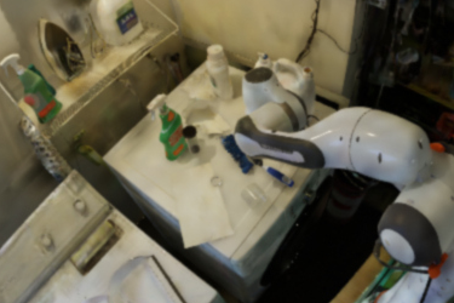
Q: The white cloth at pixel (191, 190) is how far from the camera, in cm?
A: approx. 101.4 centimeters
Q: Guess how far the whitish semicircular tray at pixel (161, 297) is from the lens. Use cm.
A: approx. 89.5 centimeters
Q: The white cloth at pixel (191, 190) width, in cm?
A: approx. 15.0 centimeters
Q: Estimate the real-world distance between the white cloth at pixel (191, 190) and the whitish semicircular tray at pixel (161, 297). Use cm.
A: approx. 36.4 centimeters
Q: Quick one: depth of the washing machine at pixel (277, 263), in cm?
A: approx. 104.9 centimeters
